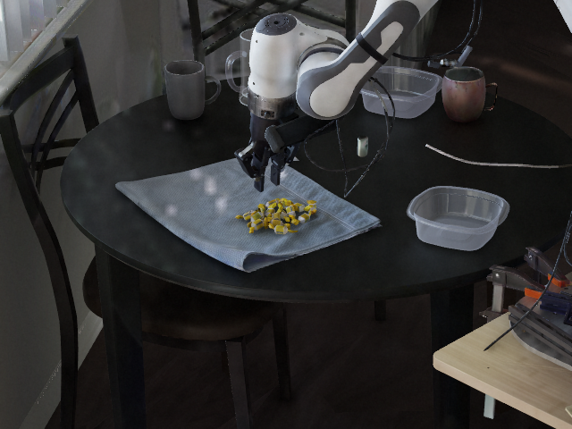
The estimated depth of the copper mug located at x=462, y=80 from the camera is 3.65 m.
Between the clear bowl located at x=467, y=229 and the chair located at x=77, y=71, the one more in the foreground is the clear bowl.
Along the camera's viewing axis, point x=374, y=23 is 2.82 m out.
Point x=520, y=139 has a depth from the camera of 3.52 m.
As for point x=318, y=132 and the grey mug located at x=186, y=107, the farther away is the grey mug located at x=186, y=107.
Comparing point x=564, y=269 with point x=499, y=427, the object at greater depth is point x=564, y=269.
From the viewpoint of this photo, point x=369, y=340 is 4.25 m away.
